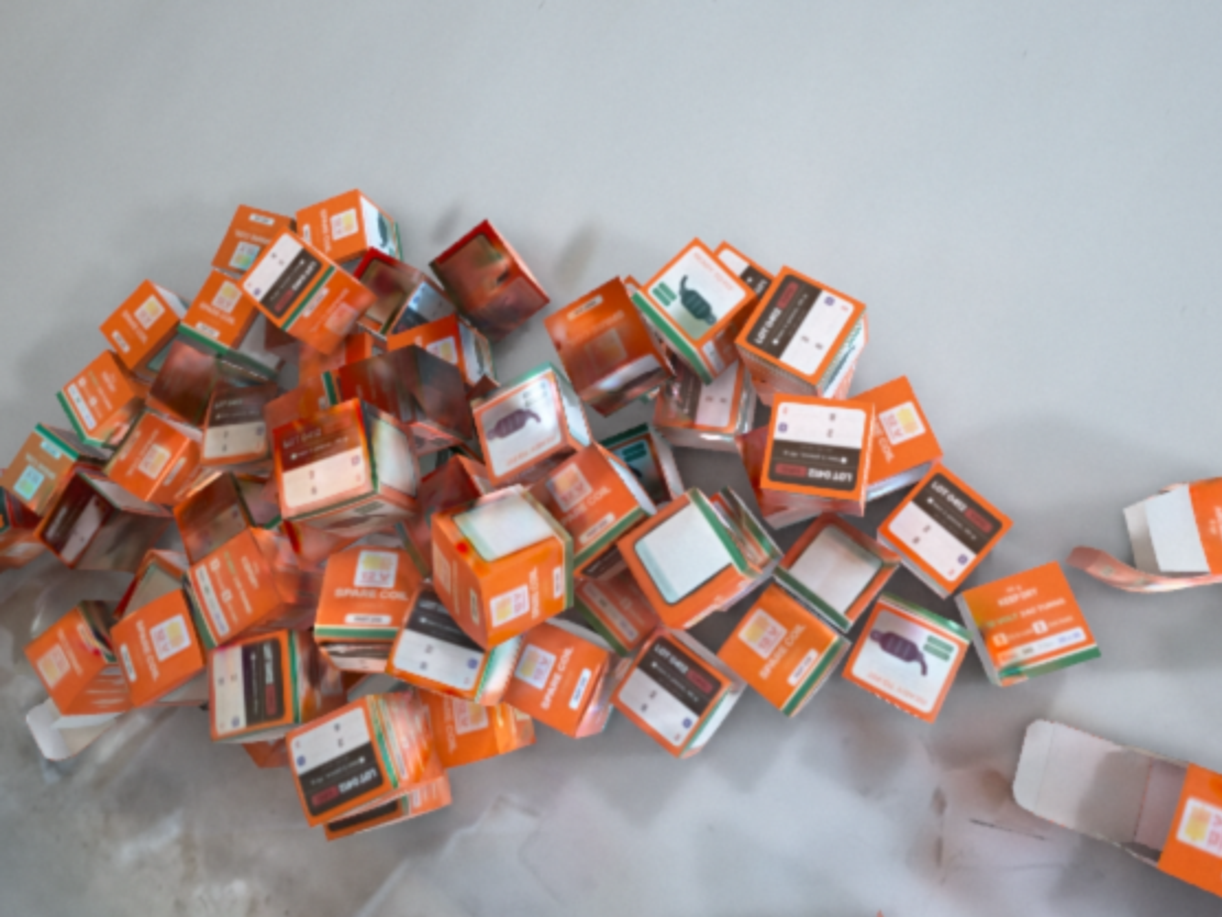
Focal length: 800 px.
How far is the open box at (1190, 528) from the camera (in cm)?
38.1
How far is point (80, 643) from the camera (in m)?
0.504
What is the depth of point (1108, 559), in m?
0.392
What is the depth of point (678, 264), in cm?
42.3
